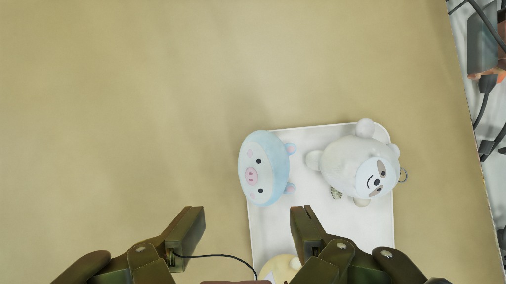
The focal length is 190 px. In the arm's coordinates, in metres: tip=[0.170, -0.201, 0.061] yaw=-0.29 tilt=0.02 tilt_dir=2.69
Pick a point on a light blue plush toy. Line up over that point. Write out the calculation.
Light blue plush toy: pixel (261, 183)
Going straight down, the gripper lands at: (252, 184)
Error right in the image ~ 0.011 m
Error up in the image ~ 0.000 m
Image right, in the arm's axes = (cos(yaw), sin(yaw)) = (cos(-0.29), sin(-0.29)) = (0.958, -0.286)
Image up, in the arm's axes = (-sin(yaw), cos(yaw)) = (0.286, 0.958)
Move = error right * image right + error up * image up = 0.011 * (0.958, -0.286) + 0.000 * (0.286, 0.958) = (0.011, -0.003) m
New position = tip + move = (0.170, -0.201) + (0.011, -0.003) = (0.181, -0.204) m
Distance to move = sqrt(0.011**2 + (-0.003)**2) = 0.011 m
Lined up before moving (within 0.02 m)? 0.011 < 0.02, so yes
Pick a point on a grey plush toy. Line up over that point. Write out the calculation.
Grey plush toy: pixel (379, 172)
Going straight down, the gripper lands at: (252, 184)
Error right in the image ~ 0.147 m
Error up in the image ~ 0.015 m
Image right, in the arm's axes = (cos(yaw), sin(yaw)) = (cos(-0.29), sin(-0.29)) = (0.958, -0.286)
Image up, in the arm's axes = (-sin(yaw), cos(yaw)) = (0.286, 0.958)
Move = error right * image right + error up * image up = 0.147 * (0.958, -0.286) + 0.015 * (0.286, 0.958) = (0.145, -0.028) m
New position = tip + move = (0.170, -0.201) + (0.145, -0.028) = (0.315, -0.229) m
Distance to move = sqrt(0.145**2 + (-0.028)**2) = 0.148 m
Lined up before moving (within 0.02 m)? 0.148 >= 0.02, so no
